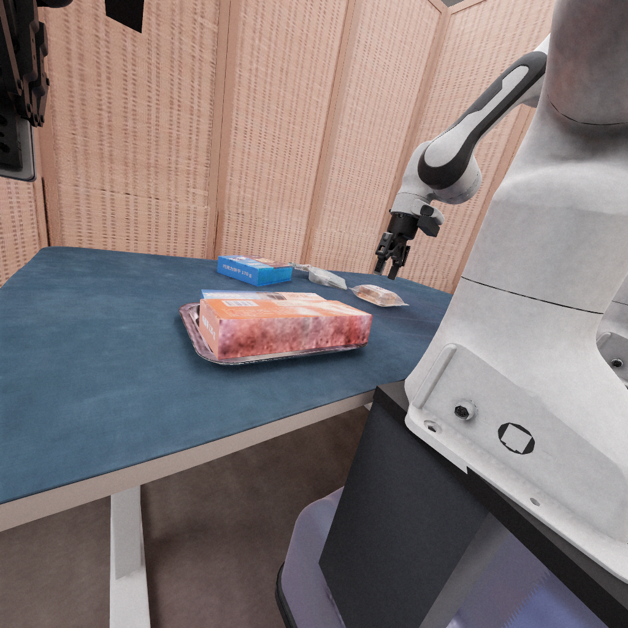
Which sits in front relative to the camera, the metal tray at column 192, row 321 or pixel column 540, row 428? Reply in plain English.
Measured from the camera, the closer of the metal tray at column 192, row 321 and pixel column 540, row 428 is pixel column 540, row 428.
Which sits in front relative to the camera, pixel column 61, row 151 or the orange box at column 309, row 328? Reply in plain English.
Measured from the camera, the closer of pixel column 61, row 151 and the orange box at column 309, row 328 is the orange box at column 309, row 328.
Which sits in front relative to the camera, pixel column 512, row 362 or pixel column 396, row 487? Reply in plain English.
Measured from the camera, the closer of pixel column 512, row 362 and pixel column 396, row 487 is pixel column 512, row 362.
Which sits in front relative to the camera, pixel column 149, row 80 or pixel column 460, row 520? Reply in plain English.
Measured from the camera, the closer of pixel column 149, row 80 and pixel column 460, row 520 is pixel column 460, row 520.
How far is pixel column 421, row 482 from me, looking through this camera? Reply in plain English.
Along the camera's viewing axis, pixel column 421, row 482 is 10.3 inches out.
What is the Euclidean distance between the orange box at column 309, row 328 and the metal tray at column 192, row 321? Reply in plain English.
The distance from the orange box at column 309, row 328 to the metal tray at column 192, row 321 is 6.1 inches.
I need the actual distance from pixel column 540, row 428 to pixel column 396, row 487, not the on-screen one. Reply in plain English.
The 3D distance between pixel column 540, row 428 and pixel column 396, row 487 comes to 6.4 inches.
